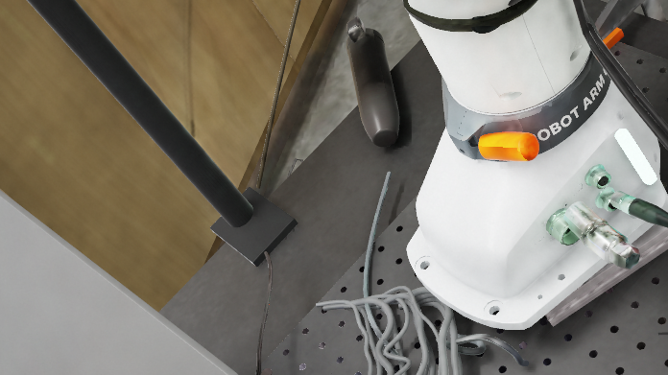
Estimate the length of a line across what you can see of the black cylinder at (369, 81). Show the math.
Physical size ≈ 3.9 cm
Edge pixels: (354, 85), (391, 77)
Apparent size = √((391 - 354)² + (85 - 77)²) = 38 px
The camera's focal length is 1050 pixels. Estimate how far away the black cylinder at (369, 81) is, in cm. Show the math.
Depth = focal length × physical size / apparent size = 1050 × 3.9 / 38 = 107.8 cm
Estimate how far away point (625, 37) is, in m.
0.997
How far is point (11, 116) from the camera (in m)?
1.626
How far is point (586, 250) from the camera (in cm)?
80.1
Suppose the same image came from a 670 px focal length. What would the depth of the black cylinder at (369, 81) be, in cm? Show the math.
Depth = focal length × physical size / apparent size = 670 × 3.9 / 38 = 68.8 cm
